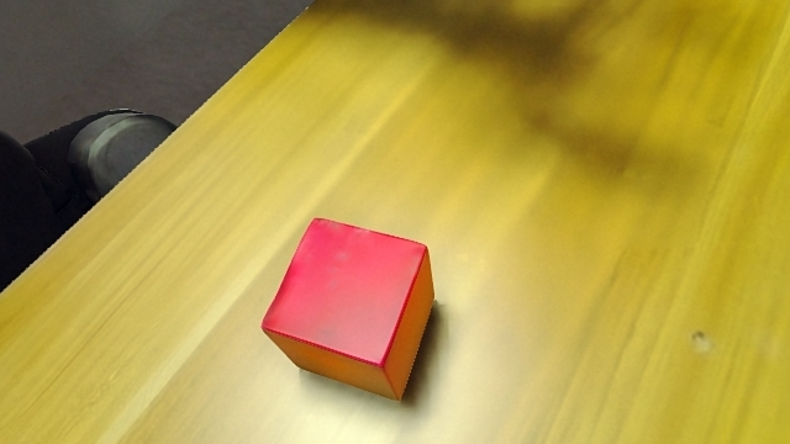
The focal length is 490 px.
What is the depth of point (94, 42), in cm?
166.3
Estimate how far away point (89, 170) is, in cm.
37.3
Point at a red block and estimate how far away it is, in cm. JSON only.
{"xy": [357, 276], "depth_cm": 14.3}
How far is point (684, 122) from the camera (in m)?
0.207
